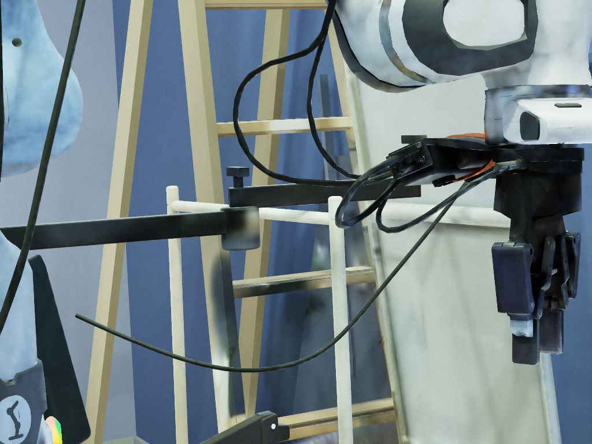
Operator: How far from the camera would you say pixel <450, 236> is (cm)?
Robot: 201.1 cm.
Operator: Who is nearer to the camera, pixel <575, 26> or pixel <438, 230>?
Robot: Pixel <575, 26>.
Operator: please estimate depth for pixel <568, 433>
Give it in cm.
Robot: 214.0 cm.
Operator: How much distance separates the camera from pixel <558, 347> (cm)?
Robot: 108.6 cm.
